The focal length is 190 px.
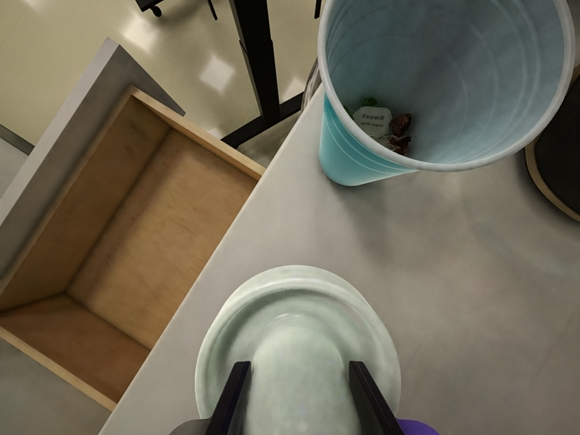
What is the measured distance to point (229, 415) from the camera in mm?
61

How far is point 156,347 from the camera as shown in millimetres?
188

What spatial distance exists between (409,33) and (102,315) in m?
0.557

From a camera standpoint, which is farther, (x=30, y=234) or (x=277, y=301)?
(x=30, y=234)

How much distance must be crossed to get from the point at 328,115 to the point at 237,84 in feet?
4.075

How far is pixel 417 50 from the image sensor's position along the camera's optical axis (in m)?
0.113

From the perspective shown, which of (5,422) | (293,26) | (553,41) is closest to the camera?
(553,41)

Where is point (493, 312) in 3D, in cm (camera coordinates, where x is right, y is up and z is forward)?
(19.7, -9.2, 18.5)

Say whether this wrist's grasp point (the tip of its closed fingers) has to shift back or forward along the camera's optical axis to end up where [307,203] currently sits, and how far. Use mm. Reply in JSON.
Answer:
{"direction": "forward", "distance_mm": 98}

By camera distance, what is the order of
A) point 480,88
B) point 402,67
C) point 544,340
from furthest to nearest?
point 544,340 > point 402,67 > point 480,88

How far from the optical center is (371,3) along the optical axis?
0.090m

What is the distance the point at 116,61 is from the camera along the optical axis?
24.6cm

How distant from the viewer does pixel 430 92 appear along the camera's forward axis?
125mm

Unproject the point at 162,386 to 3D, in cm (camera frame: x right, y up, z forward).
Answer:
(-12.4, -16.5, 18.6)

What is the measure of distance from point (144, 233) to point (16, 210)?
0.465ft

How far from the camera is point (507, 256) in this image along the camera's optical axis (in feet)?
0.611

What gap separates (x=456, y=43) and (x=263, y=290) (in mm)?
162

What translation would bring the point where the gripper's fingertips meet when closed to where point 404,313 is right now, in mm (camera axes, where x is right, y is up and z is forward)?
(107, -16, 94)

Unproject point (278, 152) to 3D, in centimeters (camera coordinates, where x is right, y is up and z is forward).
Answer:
(-1.2, 6.5, 19.2)

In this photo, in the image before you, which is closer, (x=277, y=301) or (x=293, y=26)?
(x=277, y=301)

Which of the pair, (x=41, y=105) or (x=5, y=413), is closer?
(x=5, y=413)

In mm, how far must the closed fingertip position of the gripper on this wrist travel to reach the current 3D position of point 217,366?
43

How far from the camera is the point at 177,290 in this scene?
0.352m

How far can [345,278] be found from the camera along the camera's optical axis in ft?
0.614

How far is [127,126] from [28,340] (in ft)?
1.090

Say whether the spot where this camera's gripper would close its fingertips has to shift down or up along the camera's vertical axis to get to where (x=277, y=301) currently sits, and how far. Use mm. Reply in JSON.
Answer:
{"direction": "up", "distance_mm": 31}

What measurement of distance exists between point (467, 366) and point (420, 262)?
108 millimetres
